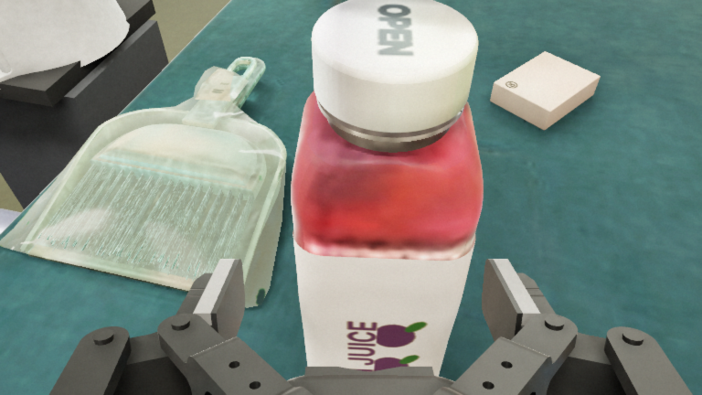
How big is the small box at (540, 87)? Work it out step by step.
Physical size: about 6.0 cm
Opposite edges: (510, 72), (577, 105)
Size in the image = sqrt((577 - 510)^2 + (105 - 72)^2) = 75 px
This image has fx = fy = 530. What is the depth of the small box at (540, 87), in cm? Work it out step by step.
Distance from the camera = focal length * physical size / size in the image = 530 * 6.0 / 75 = 42.4 cm
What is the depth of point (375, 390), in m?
0.122
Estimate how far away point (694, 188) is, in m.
0.369
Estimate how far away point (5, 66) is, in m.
0.441
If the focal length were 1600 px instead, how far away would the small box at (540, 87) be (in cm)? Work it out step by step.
Distance from the camera = focal length * physical size / size in the image = 1600 * 6.0 / 75 = 128.0 cm
